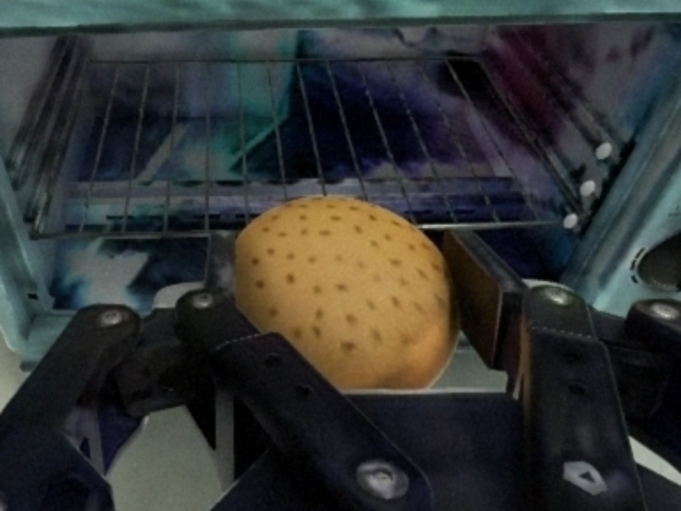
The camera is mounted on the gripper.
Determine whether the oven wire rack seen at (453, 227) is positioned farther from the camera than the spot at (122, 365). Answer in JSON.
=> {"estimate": true}
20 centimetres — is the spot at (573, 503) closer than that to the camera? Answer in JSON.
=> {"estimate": true}
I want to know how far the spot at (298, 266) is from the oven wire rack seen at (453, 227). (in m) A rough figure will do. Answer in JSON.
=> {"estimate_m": 0.12}
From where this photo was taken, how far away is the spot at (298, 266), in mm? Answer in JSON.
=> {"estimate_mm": 155}
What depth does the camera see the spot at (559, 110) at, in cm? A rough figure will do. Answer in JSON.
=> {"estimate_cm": 29}
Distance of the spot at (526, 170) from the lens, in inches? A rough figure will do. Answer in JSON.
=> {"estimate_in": 13}
